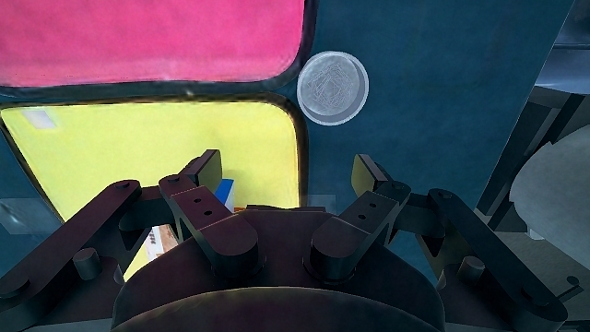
### In 3D, how far are the fingertips from point (x=395, y=143)?
A. 10.0 inches
B. 5.6 inches
C. 3.1 inches
D. 1.7 inches
B. 5.6 inches

### Forward gap along the tool axis between gripper tips and point (x=99, y=175)?
A. 3.2 inches
B. 6.6 inches
A. 3.2 inches

### Say whether point (x=265, y=48) is less than 3.2 inches from the pincer tips.
A. No
B. Yes
A. No

### In the image from the wrist camera, what shift lines the gripper up on point (x=99, y=175)?
A. 8.1 inches to the right, then 2.0 inches up
B. 8.1 inches to the left, then 2.0 inches up
C. 8.1 inches to the left, then 2.0 inches down
D. 8.1 inches to the right, then 2.0 inches down
C. 8.1 inches to the left, then 2.0 inches down

